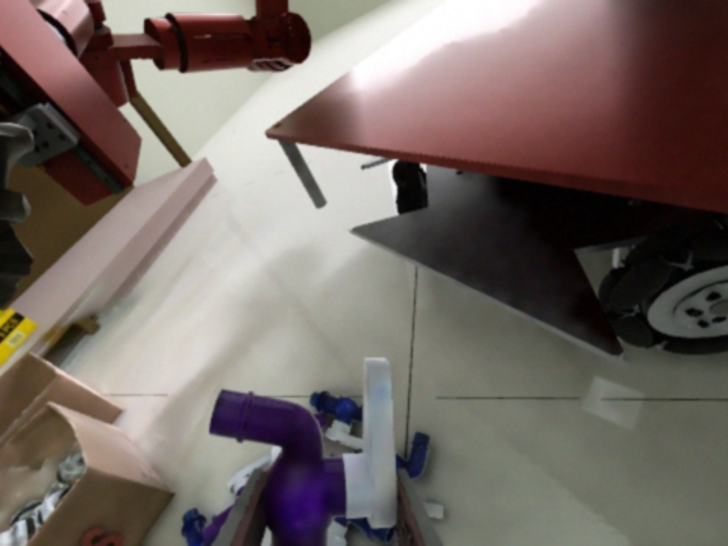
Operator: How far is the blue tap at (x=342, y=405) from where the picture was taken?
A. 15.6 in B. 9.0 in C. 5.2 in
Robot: A
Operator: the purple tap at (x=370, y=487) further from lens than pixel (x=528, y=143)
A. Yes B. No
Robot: B
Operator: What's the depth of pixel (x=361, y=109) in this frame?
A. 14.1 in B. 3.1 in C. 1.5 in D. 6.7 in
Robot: A
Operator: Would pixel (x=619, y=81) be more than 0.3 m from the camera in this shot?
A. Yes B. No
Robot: B
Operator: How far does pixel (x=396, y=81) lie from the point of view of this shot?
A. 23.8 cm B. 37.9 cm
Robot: B
